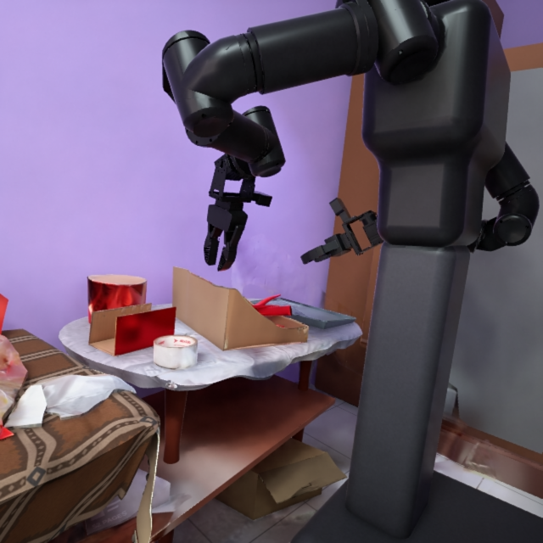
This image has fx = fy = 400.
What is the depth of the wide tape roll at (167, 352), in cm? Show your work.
Real size ≈ 8.4 cm
Edges: (153, 352), (197, 352)
Size in the image = 197 - 153 = 44 px
Distance = focal length * real size / size in the image = 400 * 8.4 / 44 = 76.4 cm
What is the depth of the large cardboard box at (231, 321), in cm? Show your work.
Real size ≈ 13.2 cm
Edges: (218, 347), (244, 296)
Size in the image = sqrt((244 - 218)^2 + (347 - 296)^2) = 57 px
Distance = focal length * real size / size in the image = 400 * 13.2 / 57 = 92.6 cm
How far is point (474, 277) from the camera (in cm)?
143.3
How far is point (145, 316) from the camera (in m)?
0.830
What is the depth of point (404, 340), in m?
0.738
